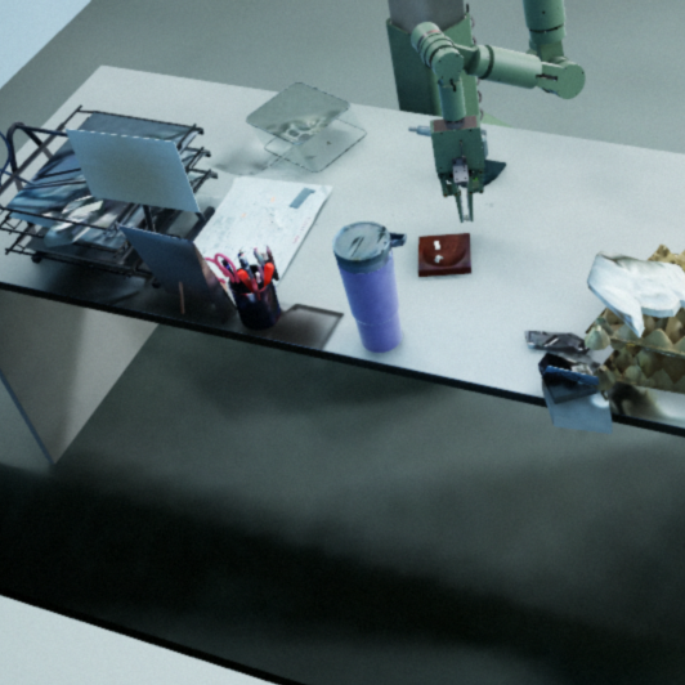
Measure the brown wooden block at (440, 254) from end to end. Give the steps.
True size: about 10.3 cm
Edges: (418, 256), (471, 253)
Size in the image = sqrt((471 - 418)^2 + (256 - 253)^2) = 53 px
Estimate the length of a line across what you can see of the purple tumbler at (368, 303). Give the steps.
True size: about 8.8 cm
Edges: (350, 307), (398, 298)
Size in the image = sqrt((398 - 350)^2 + (307 - 298)^2) = 49 px
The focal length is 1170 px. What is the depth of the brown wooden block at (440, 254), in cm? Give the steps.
Distance = focal length * true size / size in the image = 1170 * 10.3 / 53 = 227.4 cm
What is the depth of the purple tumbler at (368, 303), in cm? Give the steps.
Distance = focal length * true size / size in the image = 1170 * 8.8 / 49 = 210.1 cm
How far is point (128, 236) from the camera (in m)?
2.14
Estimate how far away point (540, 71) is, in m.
2.18
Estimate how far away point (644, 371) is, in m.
2.03
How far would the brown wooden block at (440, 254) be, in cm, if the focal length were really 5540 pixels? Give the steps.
Distance = focal length * true size / size in the image = 5540 * 10.3 / 53 = 1076.6 cm
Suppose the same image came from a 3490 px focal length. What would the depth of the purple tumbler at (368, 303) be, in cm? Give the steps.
Distance = focal length * true size / size in the image = 3490 * 8.8 / 49 = 626.8 cm
